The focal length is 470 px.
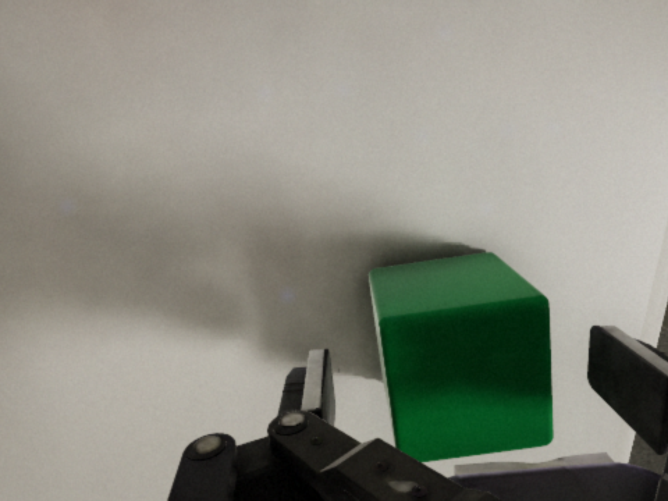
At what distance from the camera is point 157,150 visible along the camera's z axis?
0.556 ft

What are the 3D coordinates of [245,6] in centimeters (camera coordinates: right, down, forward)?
(-2.9, -8.2, 15.6)

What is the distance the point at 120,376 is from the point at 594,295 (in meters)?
0.195

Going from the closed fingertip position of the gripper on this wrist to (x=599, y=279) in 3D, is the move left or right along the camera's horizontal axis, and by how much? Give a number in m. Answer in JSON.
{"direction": "right", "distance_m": 0.062}

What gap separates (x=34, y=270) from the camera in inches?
7.17

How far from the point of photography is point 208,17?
15.8cm

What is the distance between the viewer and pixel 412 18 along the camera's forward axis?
0.157 metres

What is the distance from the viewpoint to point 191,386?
7.66 inches

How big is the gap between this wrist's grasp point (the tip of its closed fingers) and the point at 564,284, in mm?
55

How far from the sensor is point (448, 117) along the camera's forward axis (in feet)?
0.541

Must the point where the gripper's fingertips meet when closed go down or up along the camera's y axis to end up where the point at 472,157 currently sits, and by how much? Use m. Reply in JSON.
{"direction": "up", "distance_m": 0.069}

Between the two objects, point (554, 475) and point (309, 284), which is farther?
point (309, 284)

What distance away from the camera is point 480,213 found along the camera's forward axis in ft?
0.571

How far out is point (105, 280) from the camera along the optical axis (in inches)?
7.20

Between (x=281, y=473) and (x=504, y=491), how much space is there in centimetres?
4.8

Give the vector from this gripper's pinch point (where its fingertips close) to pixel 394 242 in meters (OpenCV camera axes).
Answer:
(-0.019, -0.038, 0.011)

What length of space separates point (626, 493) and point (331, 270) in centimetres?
11.9

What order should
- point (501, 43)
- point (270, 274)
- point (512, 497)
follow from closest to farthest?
point (512, 497)
point (501, 43)
point (270, 274)

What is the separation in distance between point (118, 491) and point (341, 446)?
16.1 centimetres

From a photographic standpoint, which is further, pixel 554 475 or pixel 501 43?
pixel 501 43

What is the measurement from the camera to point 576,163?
169 mm

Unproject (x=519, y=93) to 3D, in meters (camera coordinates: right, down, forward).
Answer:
(0.066, -0.055, 0.162)

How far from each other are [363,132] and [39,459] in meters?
0.195

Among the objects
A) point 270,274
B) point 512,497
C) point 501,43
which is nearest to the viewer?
point 512,497

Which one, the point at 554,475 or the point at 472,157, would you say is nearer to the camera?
the point at 554,475

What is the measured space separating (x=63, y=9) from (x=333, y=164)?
0.103m

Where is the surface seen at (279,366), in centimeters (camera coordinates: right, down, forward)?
(-2.3, 4.8, 19.2)
